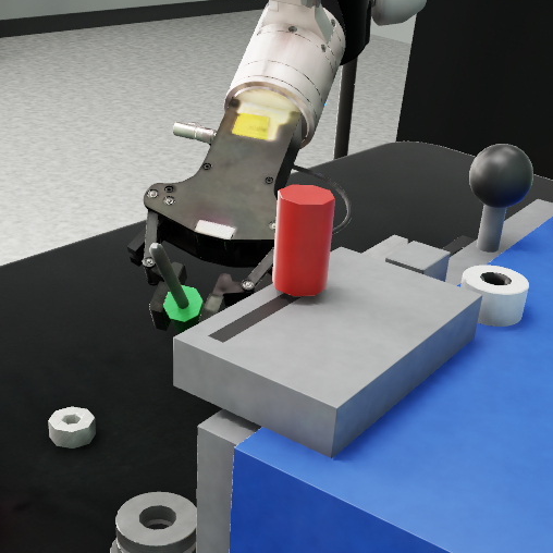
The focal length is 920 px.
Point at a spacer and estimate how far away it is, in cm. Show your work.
Location: (61, 430)
Endpoints: (49, 427), (95, 427)
Size in the image = 95 - 49 = 46 px
Physical size ~ 2.3 cm
Depth = focal length * physical size / size in the image = 920 * 2.3 / 46 = 46.0 cm
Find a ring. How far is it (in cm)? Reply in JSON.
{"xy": [145, 540], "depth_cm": 38.8}
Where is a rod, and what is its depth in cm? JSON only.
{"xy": [185, 302], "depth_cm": 45.9}
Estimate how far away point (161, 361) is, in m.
0.560
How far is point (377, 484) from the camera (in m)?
0.204
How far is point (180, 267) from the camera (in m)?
0.484
